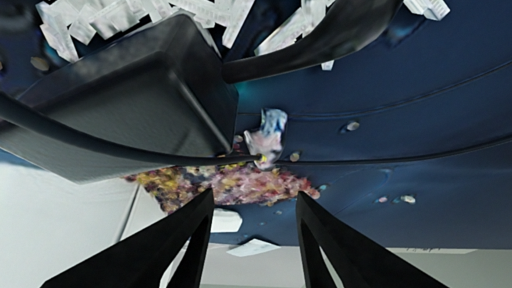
Q1. Tell me the sideways offset of the spot at pixel (484, 70) relative to the end effector. Round it.
A1. Right 13 centimeters

Q2. How far to the left or right of where the gripper is pointing is the spot at pixel (497, 221)? Round it.
A2. Right 35 centimeters

Q3. Robot, how far forward along the gripper's pointing direction is the pale flat sheet at (252, 248) from your fingertips? Round it.
A3. 19 centimeters

Q4. Camera distance of the spot at pixel (484, 70)? Round it.
A4. 12 centimeters

Q5. By how much should the gripper move forward to bring its tips level with the spot at pixel (497, 221)? Round it.
A5. 14 centimeters

